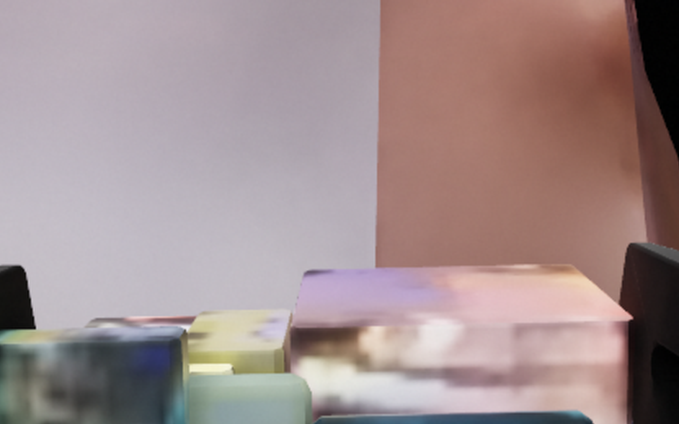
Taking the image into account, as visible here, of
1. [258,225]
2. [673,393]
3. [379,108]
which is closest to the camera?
[673,393]

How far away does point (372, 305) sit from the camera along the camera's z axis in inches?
4.85

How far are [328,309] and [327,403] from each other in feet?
0.04

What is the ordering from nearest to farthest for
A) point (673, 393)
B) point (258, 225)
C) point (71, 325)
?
point (673, 393), point (71, 325), point (258, 225)

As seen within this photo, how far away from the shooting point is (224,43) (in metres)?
0.32

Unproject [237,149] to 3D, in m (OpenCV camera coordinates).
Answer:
(-0.032, -0.020, 0.302)

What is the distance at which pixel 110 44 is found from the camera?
315 mm

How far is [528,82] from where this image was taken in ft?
1.08

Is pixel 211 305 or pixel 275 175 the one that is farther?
pixel 275 175

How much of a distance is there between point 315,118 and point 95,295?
0.09m

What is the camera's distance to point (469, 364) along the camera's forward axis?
0.11 m

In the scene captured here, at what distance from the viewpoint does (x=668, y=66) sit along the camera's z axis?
1.31 m

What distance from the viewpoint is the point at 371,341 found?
0.375 ft

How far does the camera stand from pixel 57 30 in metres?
0.32

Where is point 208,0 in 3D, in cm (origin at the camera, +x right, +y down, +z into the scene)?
(-4.5, -7.2, 32.8)

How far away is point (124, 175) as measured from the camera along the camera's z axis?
29.4cm

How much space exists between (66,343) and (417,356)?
40 millimetres

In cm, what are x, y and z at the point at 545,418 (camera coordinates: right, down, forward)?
(2.4, 2.4, 11.1)

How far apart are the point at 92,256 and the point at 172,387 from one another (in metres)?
0.18

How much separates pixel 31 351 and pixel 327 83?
8.65 inches

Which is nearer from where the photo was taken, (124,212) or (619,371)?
(619,371)

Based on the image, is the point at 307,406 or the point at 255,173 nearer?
the point at 307,406

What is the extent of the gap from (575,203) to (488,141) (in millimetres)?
35
